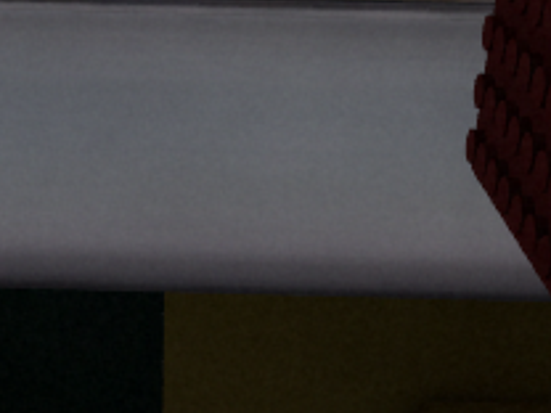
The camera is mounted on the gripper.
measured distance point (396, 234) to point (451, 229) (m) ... 0.009
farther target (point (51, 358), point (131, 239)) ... point (51, 358)
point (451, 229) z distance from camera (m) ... 0.197
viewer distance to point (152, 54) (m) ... 0.180
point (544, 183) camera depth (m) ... 0.088
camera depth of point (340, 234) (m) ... 0.196
